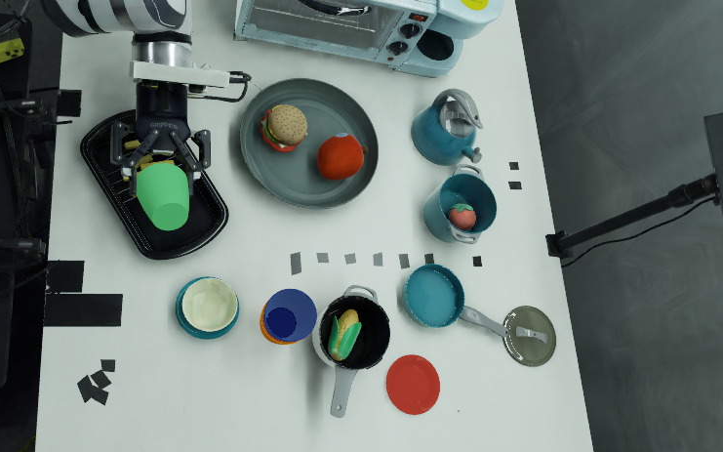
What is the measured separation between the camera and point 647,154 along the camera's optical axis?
1620 millimetres

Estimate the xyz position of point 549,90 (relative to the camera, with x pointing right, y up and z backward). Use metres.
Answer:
(0.590, 0.425, -1.998)

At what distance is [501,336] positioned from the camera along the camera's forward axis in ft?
3.73

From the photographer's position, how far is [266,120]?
3.582 ft

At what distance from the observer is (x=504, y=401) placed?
1121 mm

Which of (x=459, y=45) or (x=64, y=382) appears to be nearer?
(x=64, y=382)

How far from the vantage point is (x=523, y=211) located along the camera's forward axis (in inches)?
49.54

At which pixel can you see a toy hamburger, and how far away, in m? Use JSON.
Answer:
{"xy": [291, 130], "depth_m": 1.076}

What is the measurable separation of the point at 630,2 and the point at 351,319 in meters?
1.21

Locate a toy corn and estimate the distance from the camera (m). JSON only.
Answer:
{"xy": [347, 323], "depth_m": 1.026}

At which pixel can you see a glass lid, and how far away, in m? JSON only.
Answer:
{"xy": [537, 336], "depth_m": 1.157}

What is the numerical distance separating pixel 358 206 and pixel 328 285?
159mm

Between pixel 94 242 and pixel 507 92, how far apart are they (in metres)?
0.86

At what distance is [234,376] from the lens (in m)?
0.99

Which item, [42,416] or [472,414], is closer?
[42,416]

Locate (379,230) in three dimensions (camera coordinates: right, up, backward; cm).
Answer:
(3.2, -0.9, -114.4)

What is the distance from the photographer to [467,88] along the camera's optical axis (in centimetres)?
130.8

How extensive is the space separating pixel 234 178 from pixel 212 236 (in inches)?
4.95

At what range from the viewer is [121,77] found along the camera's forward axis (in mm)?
1077

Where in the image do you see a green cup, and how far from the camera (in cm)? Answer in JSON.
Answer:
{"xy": [171, 211], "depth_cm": 89.3}

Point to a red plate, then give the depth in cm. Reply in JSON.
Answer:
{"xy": [408, 394], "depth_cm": 106.6}

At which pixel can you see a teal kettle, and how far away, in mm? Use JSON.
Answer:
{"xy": [443, 154], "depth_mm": 1196}

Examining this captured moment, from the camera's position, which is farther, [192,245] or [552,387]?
[552,387]
